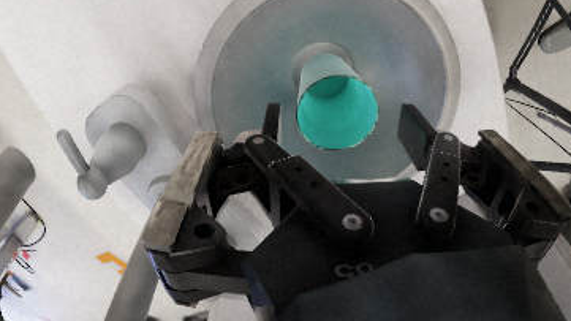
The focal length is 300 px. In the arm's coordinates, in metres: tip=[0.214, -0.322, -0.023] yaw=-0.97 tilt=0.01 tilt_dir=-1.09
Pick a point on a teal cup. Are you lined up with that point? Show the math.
Teal cup: at (320, 109)
Spot straight below the gripper: (326, 77)
Error right in the image ≈ -0.006 m
Error up in the image ≈ -0.019 m
Image right, in the arm's axes = (cos(yaw), sin(yaw)) = (cos(-0.97), sin(-0.97)) = (0.565, -0.825)
Image up, in the arm's axes = (-sin(yaw), cos(yaw)) = (0.825, 0.565)
Move = error right × image right + error up × image up = -0.006 × (0.565, -0.825) + (-0.019) × (0.825, 0.565) = (-0.019, -0.006) m
New position = tip + move = (0.214, -0.322) + (-0.019, -0.006) = (0.195, -0.328) m
Distance to move = √((-0.019)² + (-0.006)²) = 0.01992 m
Lined up (within 0.02 m)? 0.01992 < 0.02, so yes
